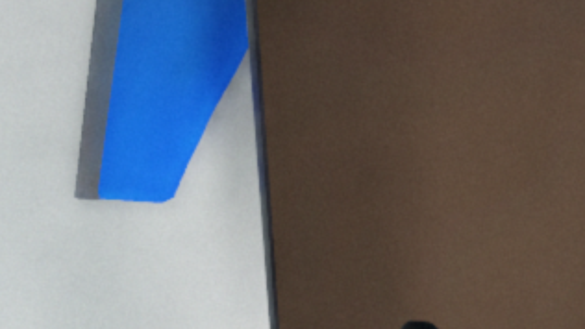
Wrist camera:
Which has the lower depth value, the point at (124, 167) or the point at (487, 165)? the point at (487, 165)
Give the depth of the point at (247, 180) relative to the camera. around 340 mm
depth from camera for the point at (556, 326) around 241 mm
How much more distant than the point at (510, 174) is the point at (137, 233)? around 131 mm
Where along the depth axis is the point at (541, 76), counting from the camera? around 199 mm
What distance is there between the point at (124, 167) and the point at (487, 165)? around 166 mm
